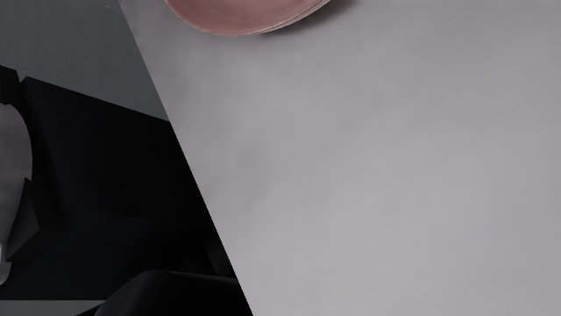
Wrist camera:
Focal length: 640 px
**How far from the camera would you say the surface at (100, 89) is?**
168.6 cm

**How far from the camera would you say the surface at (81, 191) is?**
51.8 cm

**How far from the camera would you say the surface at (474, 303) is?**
30.5 cm

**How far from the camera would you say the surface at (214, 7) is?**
42.9 cm

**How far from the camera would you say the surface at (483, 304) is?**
30.3 cm

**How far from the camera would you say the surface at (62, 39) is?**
182.2 cm

